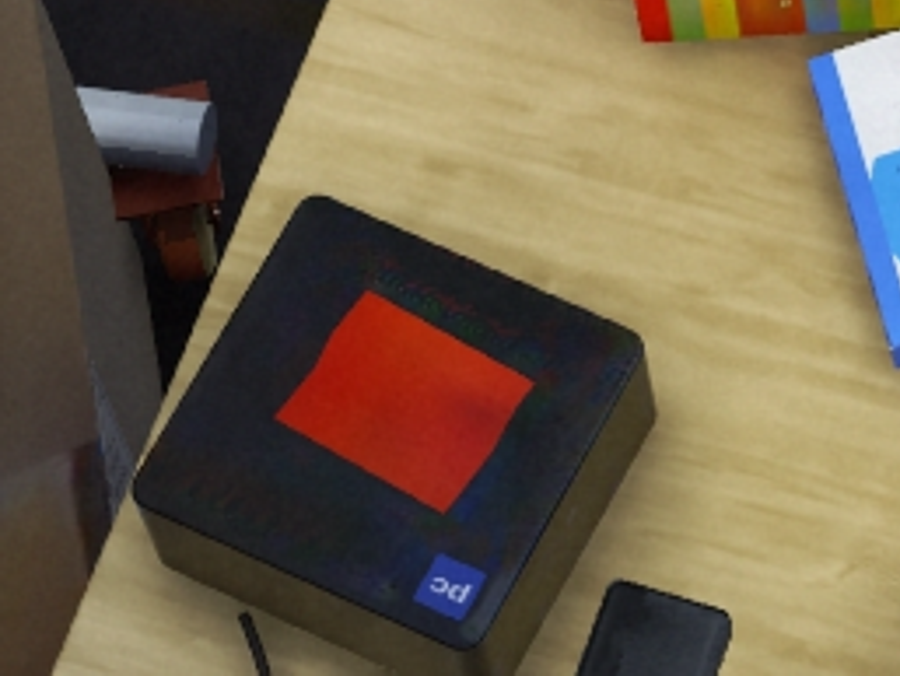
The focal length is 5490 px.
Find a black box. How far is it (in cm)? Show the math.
Pixel: (372, 390)
Edges: (206, 360), (591, 537)
Span in pixels = sqrt((591 - 206)**2 + (537 - 360)**2) = 424 px
True span ~ 12.4 cm
Depth = focal length * true span / span in pixels = 5490 * 12.4 / 424 = 160.6 cm
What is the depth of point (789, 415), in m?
1.649
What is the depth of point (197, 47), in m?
2.629
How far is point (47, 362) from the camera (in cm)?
224.6
